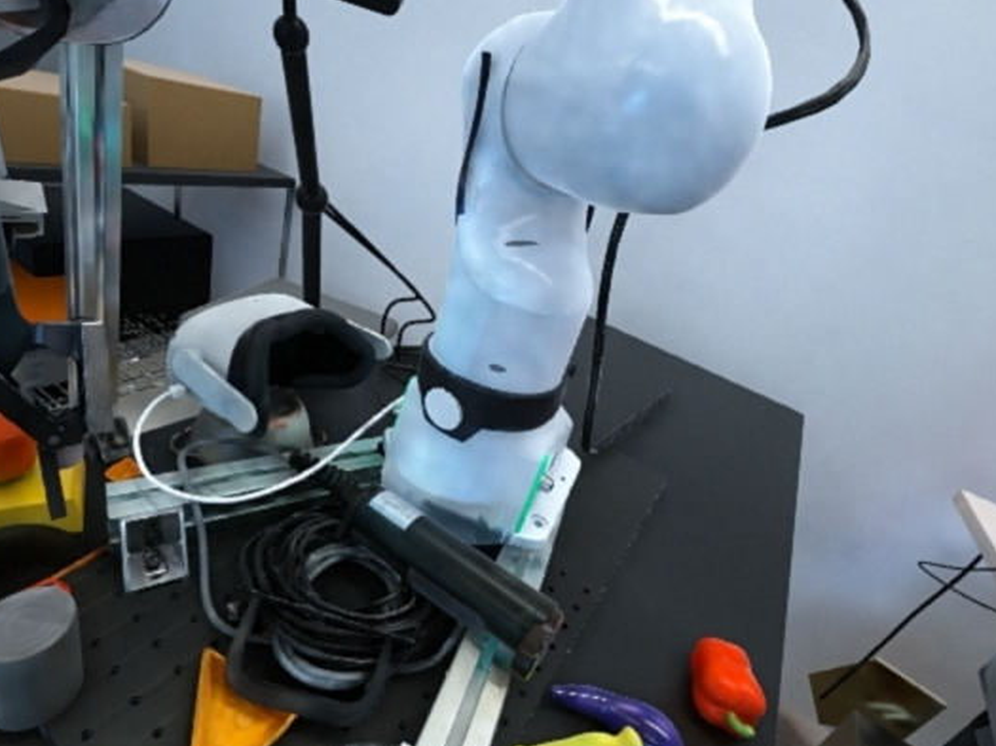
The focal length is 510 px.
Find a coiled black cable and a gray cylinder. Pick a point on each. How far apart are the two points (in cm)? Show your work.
Coiled black cable: pixel (283, 581), depth ≈ 35.8 cm
Gray cylinder: pixel (44, 625), depth ≈ 27.4 cm
Gap in the image plane ≈ 10.0 cm
Depth gap = 35.8 − 27.4 = 8.4 cm
Straight-line distance = √(gap in the image plane² + depth gap²) = √(10.0² + 8.4²) = 13.1 cm
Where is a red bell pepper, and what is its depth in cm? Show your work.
Position in the image: (727, 701)
Edge pixels: (694, 702), (753, 676)
Size in the image = √((753 − 694)² + (702 − 676)²) = 64 px
True size ≈ 4.9 cm
Depth = focal length × true size / size in the image = 510 × 4.9 / 64 = 39.0 cm
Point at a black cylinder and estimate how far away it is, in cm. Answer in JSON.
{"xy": [526, 612], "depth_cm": 33.6}
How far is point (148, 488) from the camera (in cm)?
39.8
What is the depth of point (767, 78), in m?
0.239
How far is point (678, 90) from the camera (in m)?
0.224
